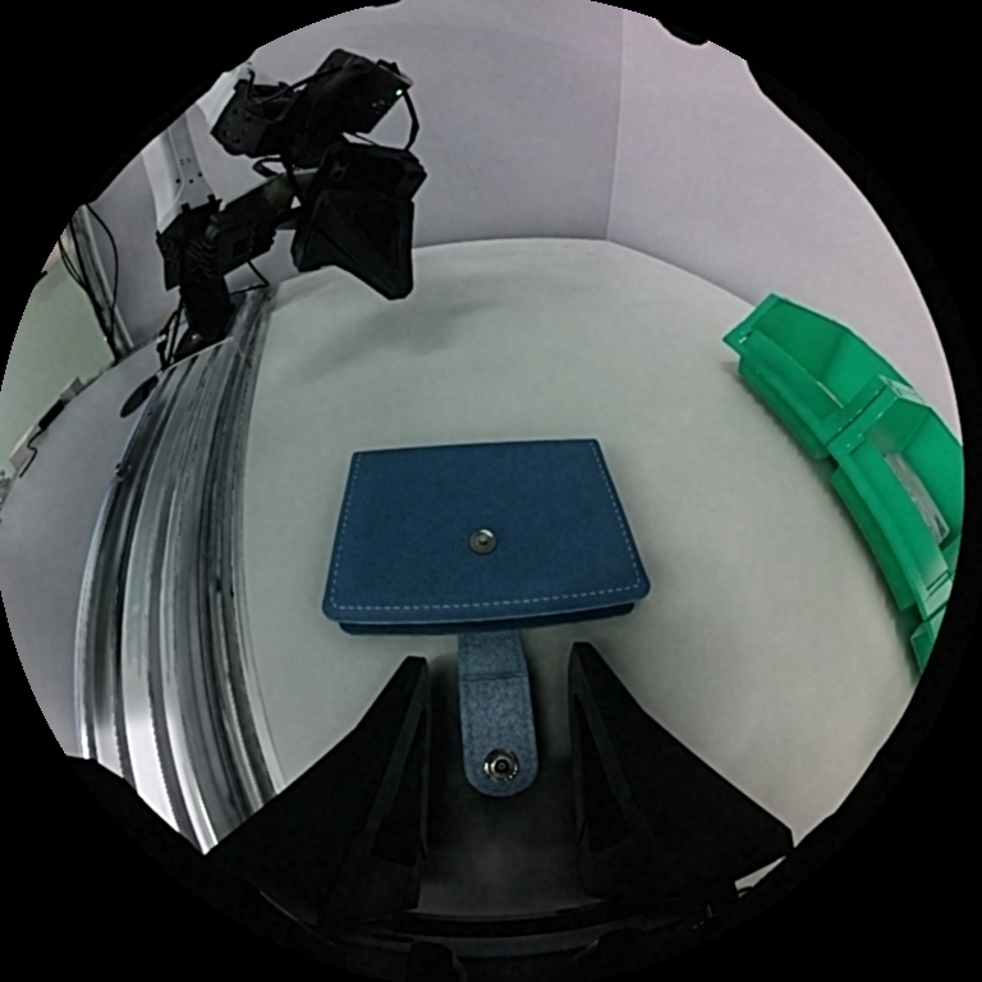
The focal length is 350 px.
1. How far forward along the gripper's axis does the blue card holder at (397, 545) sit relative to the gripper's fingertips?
0.031 meters.
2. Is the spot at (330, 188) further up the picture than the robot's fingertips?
Yes.
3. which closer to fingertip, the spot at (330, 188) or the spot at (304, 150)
The spot at (330, 188).
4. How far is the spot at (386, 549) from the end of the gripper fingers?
0.050 meters.
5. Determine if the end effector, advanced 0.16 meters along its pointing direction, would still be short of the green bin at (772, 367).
No.
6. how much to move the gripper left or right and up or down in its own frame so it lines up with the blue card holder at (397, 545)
0.030 meters left and 0.025 meters up.
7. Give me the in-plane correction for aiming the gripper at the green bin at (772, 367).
0.204 meters right and 0.092 meters up.
